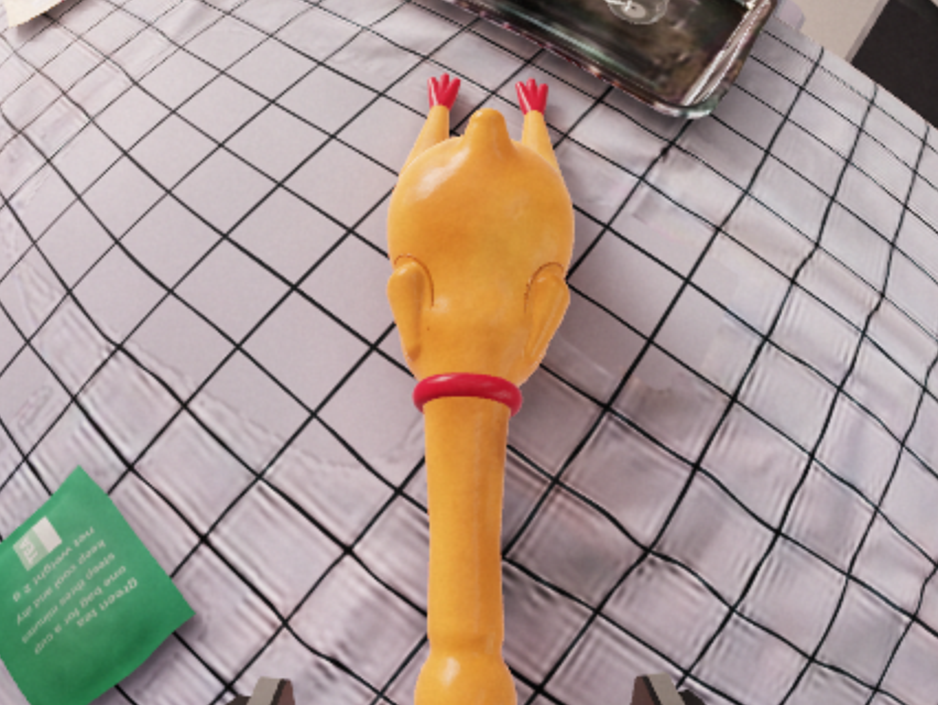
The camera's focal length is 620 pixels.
From the hand camera, give the rubber chicken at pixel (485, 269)'s vertical offset from the gripper centerline. Roughly is fine. Reply in plain English.
=> That's 0.10m up, gripper frame.
How deep is the spot at pixel (7, 620) relative to the fingertips, in the gripper's pointing direction? Roughly is fine. Reply in plain English.
=> 0.07m.
Distance between end-effector fingertips and the green packet? Roughly is fine. Reply in plain English.
=> My estimate: 0.19m.
How far left or right of the fingertips is the rubber chicken? Roughly is fine. Reply in plain English.
=> For the rubber chicken: 0.01m right.
What is the Euclidean distance from the gripper fingertips to the spot at pixel (62, 558)? Roughly is fine. Reply in plain English.
=> I estimate 0.19m.
left or right to line up w/ the spot at pixel (626, 56)? Reply in plain English.
=> Should be right.
how much to nudge the hand left or right for the spot at pixel (7, 620)
Roughly is fine. Reply in plain English.
=> 0.20m left.
